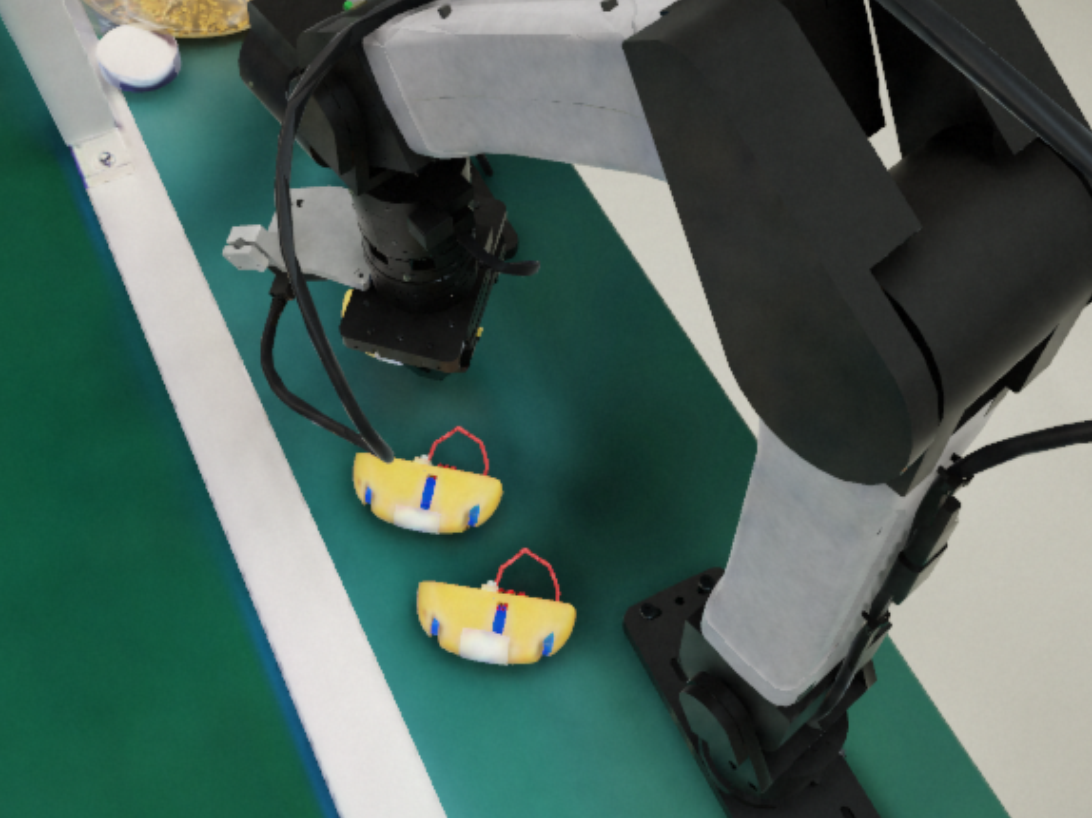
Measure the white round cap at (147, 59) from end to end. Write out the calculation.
Real size ≈ 5.8 cm
Endpoints: (97, 59), (180, 59)
Size in pixels = 180 - 97 = 83 px
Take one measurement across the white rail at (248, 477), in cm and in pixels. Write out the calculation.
Real size ≈ 5.0 cm
Endpoints: (209, 495), (287, 461)
Size in pixels = sqrt((287 - 209)^2 + (495 - 461)^2) = 85 px
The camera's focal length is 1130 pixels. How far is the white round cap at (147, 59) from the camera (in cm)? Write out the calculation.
Depth = focal length * real size / size in pixels = 1130 * 5.8 / 83 = 79.0 cm
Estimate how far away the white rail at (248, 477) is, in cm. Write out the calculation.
Depth = focal length * real size / size in pixels = 1130 * 5.0 / 85 = 66.5 cm
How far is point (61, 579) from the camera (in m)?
0.67
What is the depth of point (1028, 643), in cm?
144.4
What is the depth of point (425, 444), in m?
0.70
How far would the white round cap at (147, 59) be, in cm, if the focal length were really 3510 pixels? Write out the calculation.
Depth = focal length * real size / size in pixels = 3510 * 5.8 / 83 = 245.3 cm
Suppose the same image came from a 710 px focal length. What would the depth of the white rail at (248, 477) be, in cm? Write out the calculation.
Depth = focal length * real size / size in pixels = 710 * 5.0 / 85 = 41.8 cm
